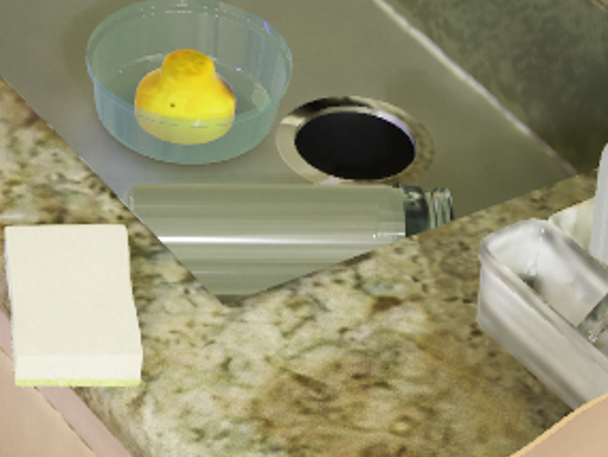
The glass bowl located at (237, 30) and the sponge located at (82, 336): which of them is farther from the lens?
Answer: the glass bowl
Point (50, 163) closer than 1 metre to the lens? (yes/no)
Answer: no
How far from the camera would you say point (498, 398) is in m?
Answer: ~2.10 metres
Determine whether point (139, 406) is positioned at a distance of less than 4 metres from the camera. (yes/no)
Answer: yes
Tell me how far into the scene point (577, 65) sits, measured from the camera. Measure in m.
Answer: ~2.48 metres
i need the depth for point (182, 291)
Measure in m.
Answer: ~2.14 metres
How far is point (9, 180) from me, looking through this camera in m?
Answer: ~2.21 metres
